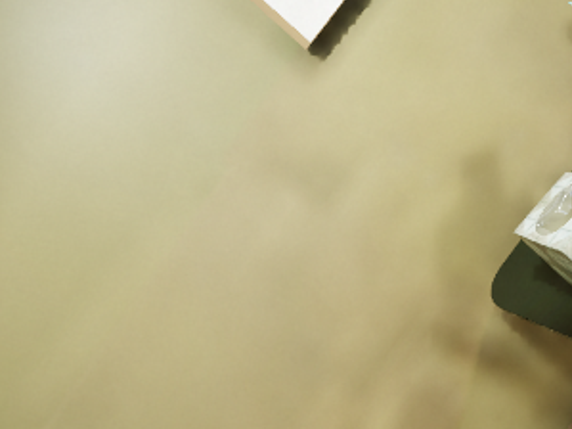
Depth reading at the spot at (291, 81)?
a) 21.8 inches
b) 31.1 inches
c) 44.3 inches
b) 31.1 inches

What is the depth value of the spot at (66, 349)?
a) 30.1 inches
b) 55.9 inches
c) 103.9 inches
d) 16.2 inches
a) 30.1 inches

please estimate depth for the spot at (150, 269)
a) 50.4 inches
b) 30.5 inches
b) 30.5 inches

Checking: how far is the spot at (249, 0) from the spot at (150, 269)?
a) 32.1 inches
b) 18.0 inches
b) 18.0 inches

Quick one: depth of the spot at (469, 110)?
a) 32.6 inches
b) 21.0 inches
a) 32.6 inches

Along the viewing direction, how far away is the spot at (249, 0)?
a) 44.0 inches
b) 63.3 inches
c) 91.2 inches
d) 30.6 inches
d) 30.6 inches

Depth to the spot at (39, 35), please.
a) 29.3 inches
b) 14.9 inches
a) 29.3 inches

